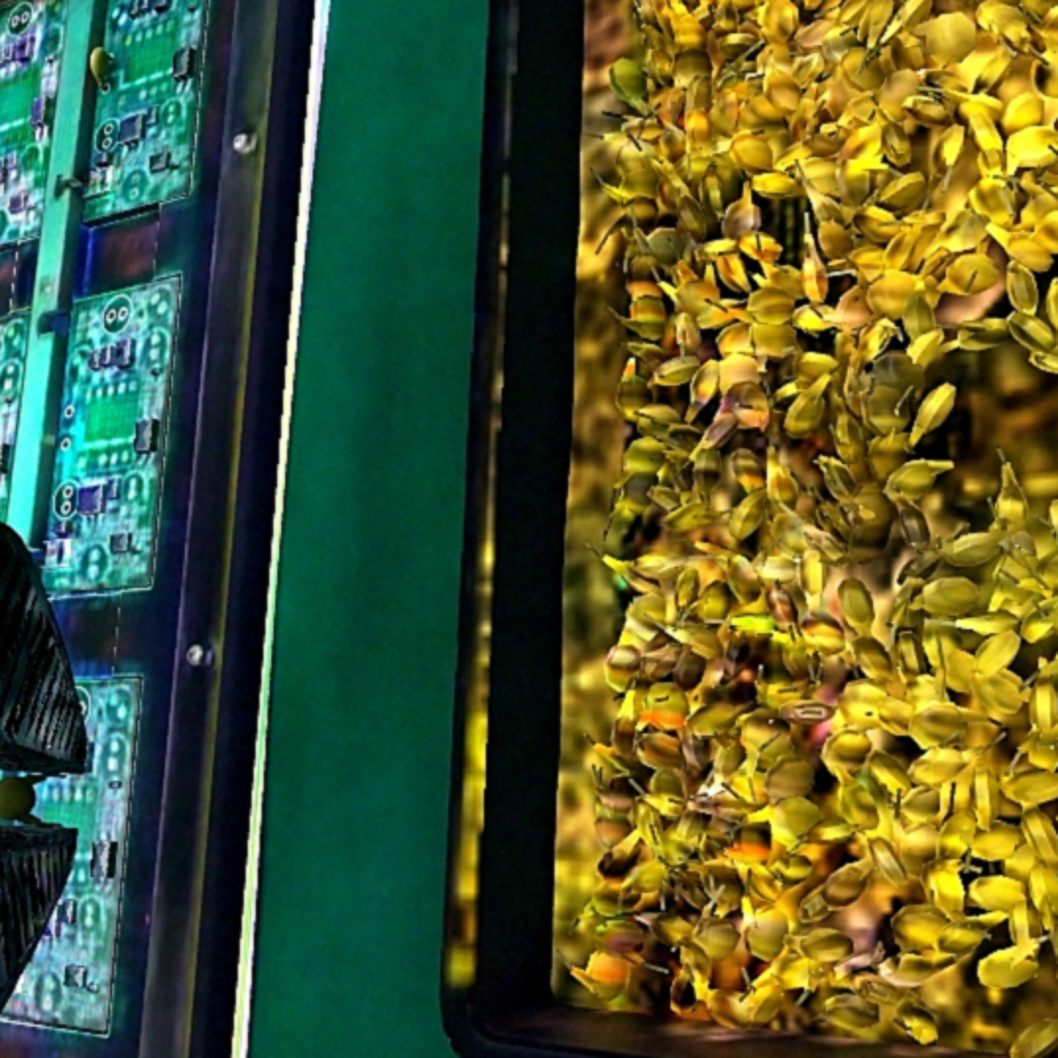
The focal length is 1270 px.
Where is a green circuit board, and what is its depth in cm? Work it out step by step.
Position in the image: (85, 539)
Edges: (95, 589), (124, 289)
Apparent size = √((124 − 95)² + (589 − 289)²) = 301 px
True size ≈ 6.6 cm
Distance from the camera = focal length × true size / apparent size = 1270 × 6.6 / 301 = 27.8 cm
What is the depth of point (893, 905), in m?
0.154
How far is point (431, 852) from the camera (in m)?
0.203
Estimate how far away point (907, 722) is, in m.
0.154
